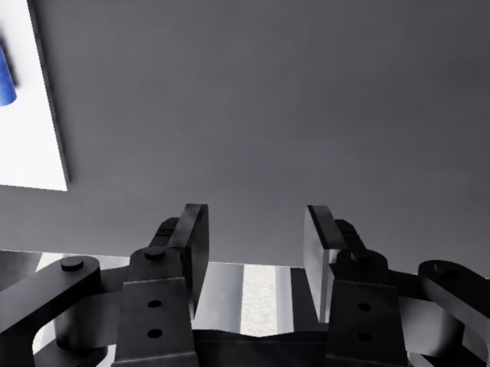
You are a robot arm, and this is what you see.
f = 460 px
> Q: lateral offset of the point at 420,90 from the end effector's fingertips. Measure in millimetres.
From here, 87 millimetres to the right.
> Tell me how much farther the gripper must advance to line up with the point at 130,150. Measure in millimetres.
131 millimetres more.
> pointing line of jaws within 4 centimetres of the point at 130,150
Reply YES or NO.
NO
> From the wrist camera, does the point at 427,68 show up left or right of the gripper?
Right, no doubt.
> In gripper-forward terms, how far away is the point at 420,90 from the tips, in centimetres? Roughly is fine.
11 centimetres in the pointing direction.
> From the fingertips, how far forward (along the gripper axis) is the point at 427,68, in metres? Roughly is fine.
Around 0.10 metres to go.
